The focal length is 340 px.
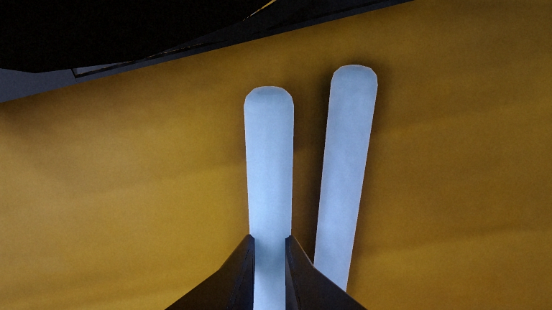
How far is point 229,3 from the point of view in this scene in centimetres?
2.0

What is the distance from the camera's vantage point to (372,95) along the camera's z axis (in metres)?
0.097

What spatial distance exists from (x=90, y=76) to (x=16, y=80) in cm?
1.7

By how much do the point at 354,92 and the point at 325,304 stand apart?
0.184ft

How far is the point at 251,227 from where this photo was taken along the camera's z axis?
10.9cm

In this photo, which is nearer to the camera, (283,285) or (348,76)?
(348,76)

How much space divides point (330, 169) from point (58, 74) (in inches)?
3.02

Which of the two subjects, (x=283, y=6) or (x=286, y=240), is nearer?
(x=283, y=6)

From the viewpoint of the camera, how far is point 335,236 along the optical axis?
0.116m

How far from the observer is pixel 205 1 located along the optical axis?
2.0 cm

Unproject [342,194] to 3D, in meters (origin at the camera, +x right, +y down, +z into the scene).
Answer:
(0.021, 0.013, 0.109)

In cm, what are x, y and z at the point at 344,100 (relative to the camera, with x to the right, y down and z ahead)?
(1.9, -1.6, 9.7)

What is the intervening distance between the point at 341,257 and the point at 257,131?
5.9cm

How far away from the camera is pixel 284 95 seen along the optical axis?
0.089 metres

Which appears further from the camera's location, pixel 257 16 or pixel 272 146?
pixel 272 146

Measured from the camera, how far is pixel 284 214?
0.340 ft

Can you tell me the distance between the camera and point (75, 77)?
0.079 metres
